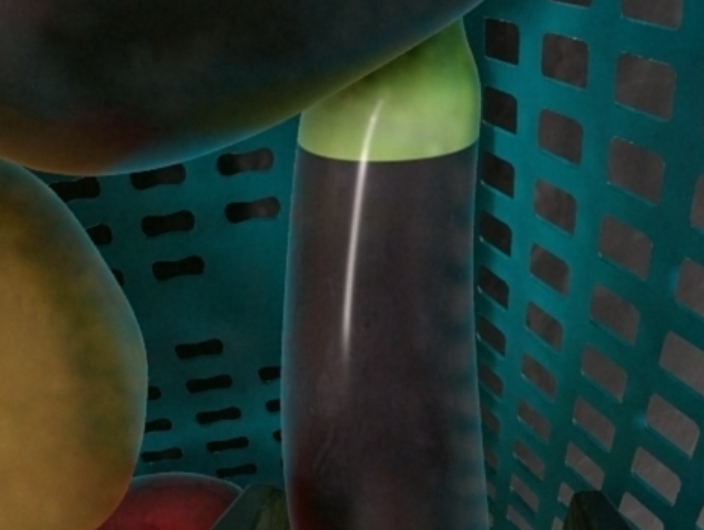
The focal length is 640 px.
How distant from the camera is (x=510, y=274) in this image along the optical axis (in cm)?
10.0

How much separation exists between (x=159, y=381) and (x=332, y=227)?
0.197 ft

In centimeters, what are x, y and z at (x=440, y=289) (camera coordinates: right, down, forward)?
(1.2, 0.3, 8.8)

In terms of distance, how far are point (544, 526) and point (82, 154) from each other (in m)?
0.104

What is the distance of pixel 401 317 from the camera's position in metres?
0.087

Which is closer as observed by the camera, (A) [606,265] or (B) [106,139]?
(B) [106,139]

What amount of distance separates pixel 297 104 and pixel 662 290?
47 mm

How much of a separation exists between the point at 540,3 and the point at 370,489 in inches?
2.96

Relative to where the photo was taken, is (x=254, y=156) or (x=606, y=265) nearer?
(x=606, y=265)

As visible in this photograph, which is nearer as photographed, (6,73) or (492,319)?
(6,73)

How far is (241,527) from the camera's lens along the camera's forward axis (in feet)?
0.282

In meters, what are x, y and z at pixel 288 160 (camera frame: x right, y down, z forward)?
(-0.011, -0.017, 0.106)

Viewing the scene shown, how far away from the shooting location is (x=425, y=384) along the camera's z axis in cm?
9.2

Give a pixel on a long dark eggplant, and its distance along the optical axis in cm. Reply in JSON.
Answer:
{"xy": [355, 346], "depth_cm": 8.9}

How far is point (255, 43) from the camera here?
0.155 feet

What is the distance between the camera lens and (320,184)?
0.277 feet

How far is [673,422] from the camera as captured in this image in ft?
0.582

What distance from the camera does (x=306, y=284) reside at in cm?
9.0
